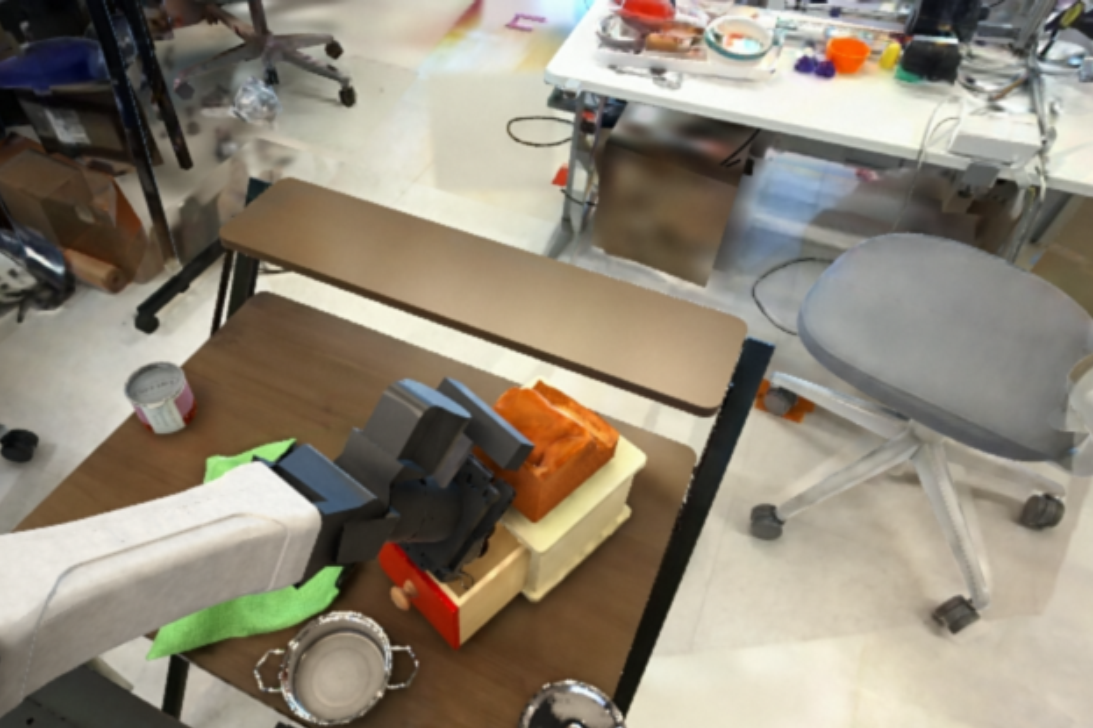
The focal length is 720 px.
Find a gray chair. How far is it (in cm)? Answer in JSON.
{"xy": [1021, 351], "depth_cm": 125.6}
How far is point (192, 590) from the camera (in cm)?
36.6
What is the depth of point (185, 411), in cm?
83.7
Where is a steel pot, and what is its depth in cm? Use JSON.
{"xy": [339, 686], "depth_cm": 65.7}
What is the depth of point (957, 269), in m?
1.399
